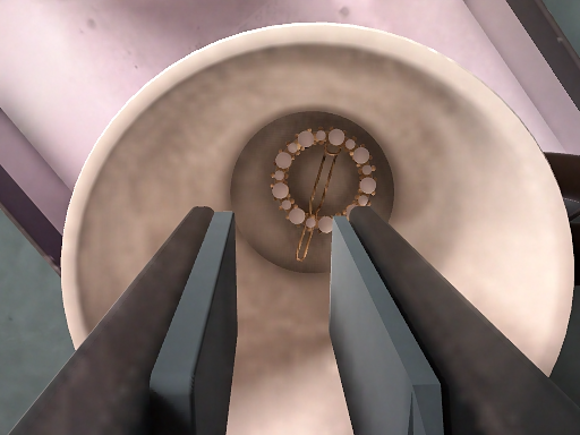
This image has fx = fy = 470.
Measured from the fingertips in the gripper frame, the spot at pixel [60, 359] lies four inches left, three inches down and five inches forward.
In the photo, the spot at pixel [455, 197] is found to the right of the gripper.
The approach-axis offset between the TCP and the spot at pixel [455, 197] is one inch.
